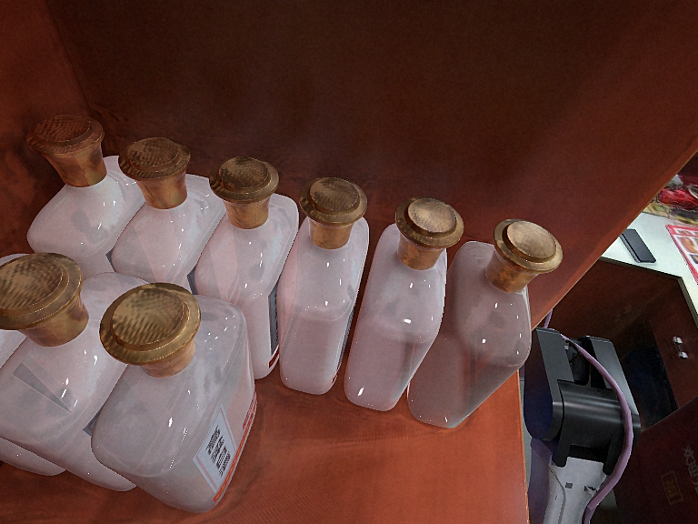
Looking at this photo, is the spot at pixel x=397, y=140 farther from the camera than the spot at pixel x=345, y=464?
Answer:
no
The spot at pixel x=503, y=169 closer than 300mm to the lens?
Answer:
yes
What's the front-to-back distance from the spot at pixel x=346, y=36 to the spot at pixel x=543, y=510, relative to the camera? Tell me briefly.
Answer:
Roughly 277mm farther from the camera.
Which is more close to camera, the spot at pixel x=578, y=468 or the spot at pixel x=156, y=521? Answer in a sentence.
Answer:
The spot at pixel x=156, y=521 is nearer.
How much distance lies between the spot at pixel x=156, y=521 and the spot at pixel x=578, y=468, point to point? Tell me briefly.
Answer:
Estimated: 403mm.
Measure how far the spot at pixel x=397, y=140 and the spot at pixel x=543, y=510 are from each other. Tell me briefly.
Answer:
Roughly 441mm in a straight line.
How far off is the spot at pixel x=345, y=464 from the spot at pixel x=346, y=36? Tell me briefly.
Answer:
About 200mm apart.
